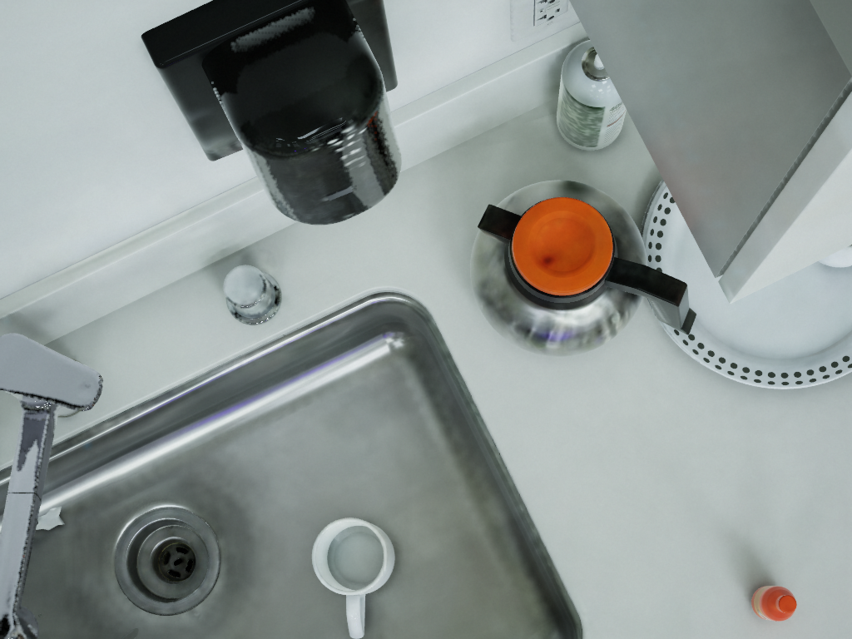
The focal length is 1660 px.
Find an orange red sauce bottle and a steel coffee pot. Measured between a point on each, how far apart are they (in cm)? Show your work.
Orange red sauce bottle: pixel (771, 602), depth: about 151.2 cm
Steel coffee pot: pixel (604, 315), depth: about 152.1 cm
Gap across the image: about 30.2 cm
Depth gap = 152.1 - 151.2 = 0.9 cm
Total distance = sqrt(gap across the image^2 + depth gap^2) = sqrt(30.2^2 + 0.9^2) = 30.2 cm
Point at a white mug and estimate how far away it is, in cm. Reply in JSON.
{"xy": [353, 549], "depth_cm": 174.9}
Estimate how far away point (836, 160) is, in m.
0.790
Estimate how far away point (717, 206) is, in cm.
105.9
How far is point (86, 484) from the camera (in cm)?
177.4
